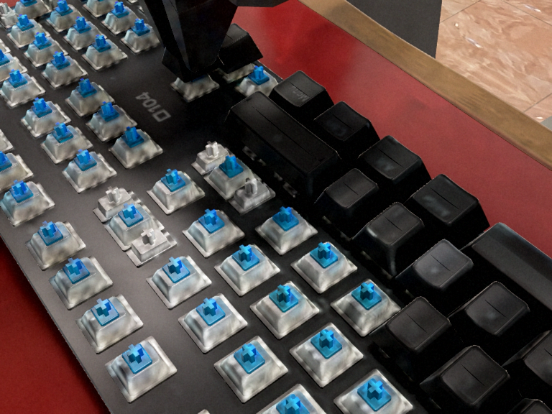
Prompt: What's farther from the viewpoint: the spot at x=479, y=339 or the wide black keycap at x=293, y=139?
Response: The wide black keycap at x=293, y=139

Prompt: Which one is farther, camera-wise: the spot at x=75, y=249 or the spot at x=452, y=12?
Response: The spot at x=452, y=12

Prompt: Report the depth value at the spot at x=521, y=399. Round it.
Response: 17 centimeters

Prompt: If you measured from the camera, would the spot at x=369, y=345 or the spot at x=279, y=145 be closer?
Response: The spot at x=369, y=345

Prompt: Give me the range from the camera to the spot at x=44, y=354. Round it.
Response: 21 centimeters

